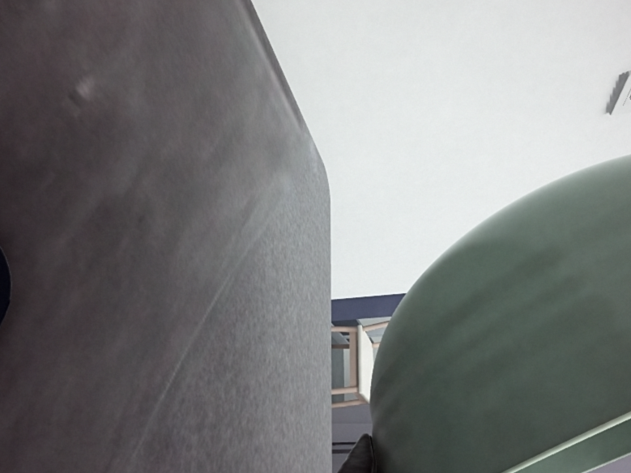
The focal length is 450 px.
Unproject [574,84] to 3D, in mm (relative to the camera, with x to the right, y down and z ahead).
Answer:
(379, -222, 631)

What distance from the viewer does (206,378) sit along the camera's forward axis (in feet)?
1.097

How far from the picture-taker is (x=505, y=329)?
7.1cm

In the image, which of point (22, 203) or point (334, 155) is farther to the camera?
point (334, 155)

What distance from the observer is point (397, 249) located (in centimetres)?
113.8

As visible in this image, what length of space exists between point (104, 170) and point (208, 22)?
0.219 meters

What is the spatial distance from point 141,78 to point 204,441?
0.253 m

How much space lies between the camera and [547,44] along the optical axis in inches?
22.48

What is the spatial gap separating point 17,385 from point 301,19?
50.0 cm

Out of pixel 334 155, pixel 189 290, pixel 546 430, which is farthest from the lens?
pixel 334 155

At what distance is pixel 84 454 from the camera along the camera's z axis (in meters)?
0.219

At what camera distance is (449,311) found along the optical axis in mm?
82

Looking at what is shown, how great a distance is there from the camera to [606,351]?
0.058 m

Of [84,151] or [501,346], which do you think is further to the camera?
[84,151]

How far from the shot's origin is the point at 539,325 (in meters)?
0.067

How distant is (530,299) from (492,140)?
2.457 feet

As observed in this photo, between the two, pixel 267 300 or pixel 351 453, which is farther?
pixel 267 300

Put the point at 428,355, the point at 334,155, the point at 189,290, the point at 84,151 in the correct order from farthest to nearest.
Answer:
the point at 334,155 > the point at 189,290 > the point at 84,151 > the point at 428,355

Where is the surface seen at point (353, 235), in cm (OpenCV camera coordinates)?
(9.3, -0.3, 107.2)

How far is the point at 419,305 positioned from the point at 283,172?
0.490 m

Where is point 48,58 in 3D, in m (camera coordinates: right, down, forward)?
(-0.130, -0.087, 0.225)

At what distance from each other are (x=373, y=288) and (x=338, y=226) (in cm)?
43.5

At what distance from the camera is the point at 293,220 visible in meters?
0.590
